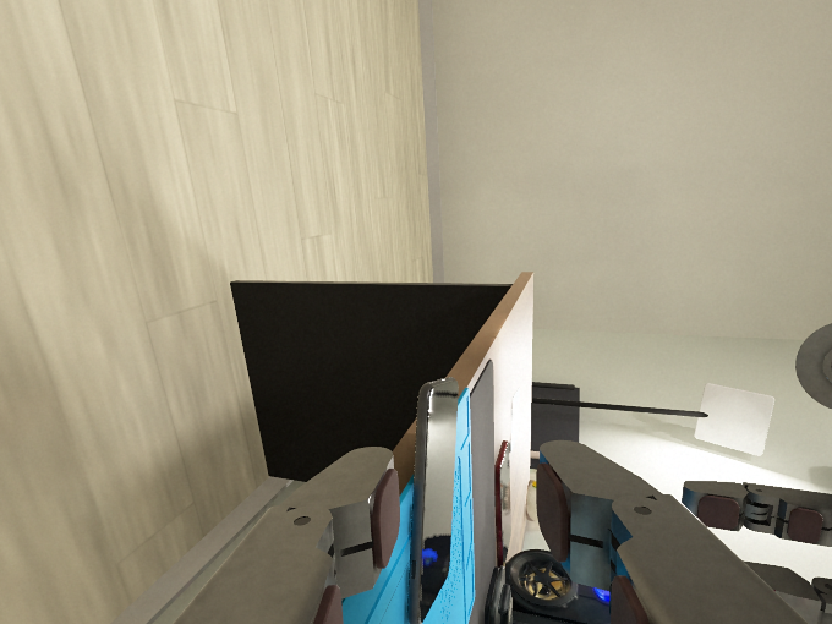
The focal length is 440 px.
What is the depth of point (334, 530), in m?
0.143
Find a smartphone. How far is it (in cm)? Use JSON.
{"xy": [502, 520], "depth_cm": 56.4}
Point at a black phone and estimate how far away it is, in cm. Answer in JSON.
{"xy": [437, 494], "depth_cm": 26.5}
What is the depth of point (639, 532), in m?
0.121
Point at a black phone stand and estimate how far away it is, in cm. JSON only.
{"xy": [498, 592], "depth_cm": 52.0}
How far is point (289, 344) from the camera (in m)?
1.110
